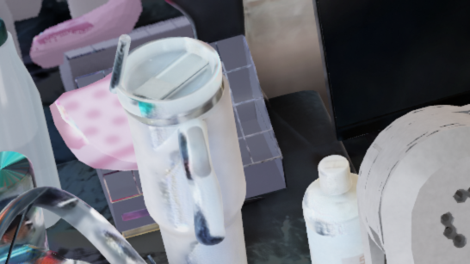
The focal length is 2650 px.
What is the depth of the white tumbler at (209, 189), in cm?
254.7
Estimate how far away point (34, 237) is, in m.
2.68
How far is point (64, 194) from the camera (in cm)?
260.9
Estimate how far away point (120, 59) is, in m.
2.45
